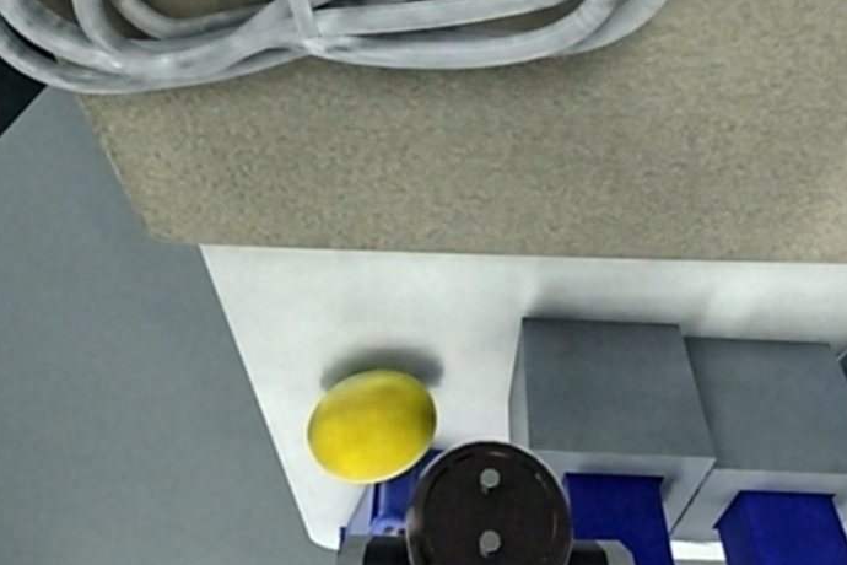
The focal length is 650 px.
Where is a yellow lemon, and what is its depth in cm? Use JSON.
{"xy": [365, 434], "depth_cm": 36.1}
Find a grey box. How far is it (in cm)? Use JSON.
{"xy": [626, 415], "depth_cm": 32.5}
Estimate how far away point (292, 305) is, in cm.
36.7
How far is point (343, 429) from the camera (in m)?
0.366
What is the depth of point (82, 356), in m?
1.744
